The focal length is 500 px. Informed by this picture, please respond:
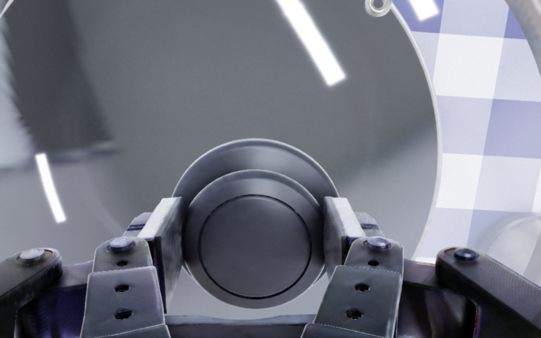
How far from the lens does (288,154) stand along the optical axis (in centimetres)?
16.1

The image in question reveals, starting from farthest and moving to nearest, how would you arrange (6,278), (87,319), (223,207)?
(223,207)
(6,278)
(87,319)

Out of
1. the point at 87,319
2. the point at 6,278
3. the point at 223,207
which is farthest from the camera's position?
the point at 223,207

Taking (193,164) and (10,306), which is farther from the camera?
(193,164)

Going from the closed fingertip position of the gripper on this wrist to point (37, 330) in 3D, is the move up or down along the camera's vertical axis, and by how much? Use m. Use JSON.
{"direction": "down", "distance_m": 0.017}

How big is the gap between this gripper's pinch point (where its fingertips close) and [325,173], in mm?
28

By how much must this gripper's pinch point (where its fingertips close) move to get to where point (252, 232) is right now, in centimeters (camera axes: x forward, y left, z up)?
(-1.5, 0.1, -0.2)

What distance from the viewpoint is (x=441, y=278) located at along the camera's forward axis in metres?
0.11

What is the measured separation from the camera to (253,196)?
148 mm

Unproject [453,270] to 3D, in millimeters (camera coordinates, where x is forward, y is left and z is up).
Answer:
(105, -38, -21)

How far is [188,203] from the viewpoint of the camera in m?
0.16

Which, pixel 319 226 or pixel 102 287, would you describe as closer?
pixel 102 287

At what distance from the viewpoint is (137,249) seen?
11.5 cm

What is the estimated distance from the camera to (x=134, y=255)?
112 mm

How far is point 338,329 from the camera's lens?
71mm

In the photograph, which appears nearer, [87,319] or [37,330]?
[87,319]

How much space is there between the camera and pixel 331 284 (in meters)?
0.09

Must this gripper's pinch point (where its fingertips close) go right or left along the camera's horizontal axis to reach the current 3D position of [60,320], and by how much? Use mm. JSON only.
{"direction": "left", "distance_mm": 41}

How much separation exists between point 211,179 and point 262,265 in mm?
32

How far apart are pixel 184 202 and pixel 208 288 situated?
1.14 inches

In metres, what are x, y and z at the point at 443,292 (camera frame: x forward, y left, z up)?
(0.108, -0.037, -0.027)

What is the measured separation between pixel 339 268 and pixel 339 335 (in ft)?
0.09

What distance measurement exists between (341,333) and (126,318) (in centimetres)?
3.5

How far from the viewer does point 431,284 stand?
0.11m

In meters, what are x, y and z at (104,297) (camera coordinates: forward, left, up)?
(0.085, 0.028, -0.022)
